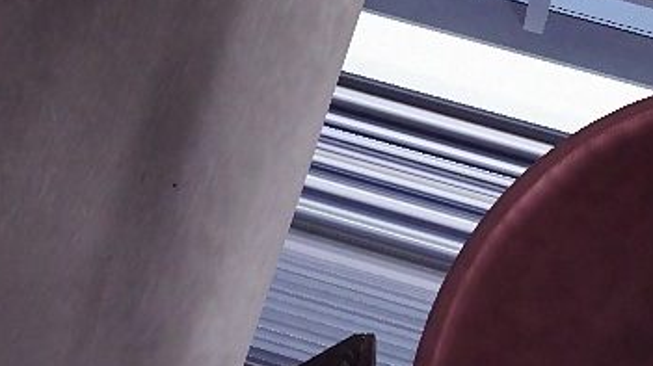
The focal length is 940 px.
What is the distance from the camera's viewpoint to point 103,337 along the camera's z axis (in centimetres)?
53.6

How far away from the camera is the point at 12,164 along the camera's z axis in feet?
1.248

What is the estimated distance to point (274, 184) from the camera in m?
0.806

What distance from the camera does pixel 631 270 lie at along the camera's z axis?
211mm

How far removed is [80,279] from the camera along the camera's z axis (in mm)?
481

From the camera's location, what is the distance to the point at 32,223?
0.413 meters

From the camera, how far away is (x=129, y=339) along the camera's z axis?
57.8 cm

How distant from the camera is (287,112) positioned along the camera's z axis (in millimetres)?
771
